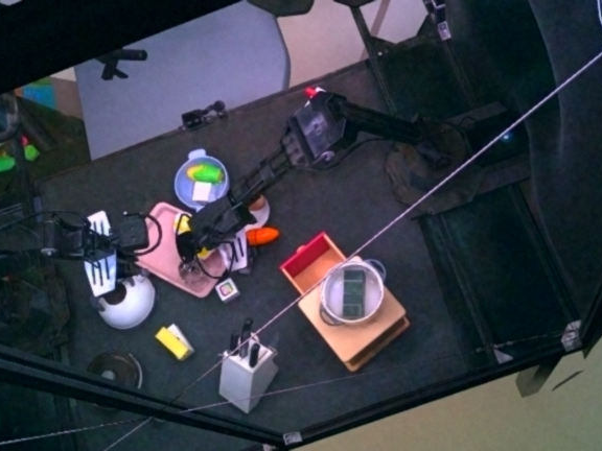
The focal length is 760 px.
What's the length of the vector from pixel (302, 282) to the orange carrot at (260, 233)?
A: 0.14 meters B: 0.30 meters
A
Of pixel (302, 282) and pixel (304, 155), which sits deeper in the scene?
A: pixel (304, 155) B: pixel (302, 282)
B
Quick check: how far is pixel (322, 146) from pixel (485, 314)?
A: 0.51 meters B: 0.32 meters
A
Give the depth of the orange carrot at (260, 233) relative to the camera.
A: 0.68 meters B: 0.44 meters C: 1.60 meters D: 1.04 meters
C
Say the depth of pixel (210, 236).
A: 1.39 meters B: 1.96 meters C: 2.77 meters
A
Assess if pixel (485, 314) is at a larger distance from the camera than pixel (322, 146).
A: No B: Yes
B
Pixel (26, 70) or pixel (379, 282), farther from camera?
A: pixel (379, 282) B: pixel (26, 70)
A
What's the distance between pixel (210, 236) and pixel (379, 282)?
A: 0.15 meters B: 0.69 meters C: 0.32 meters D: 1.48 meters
C
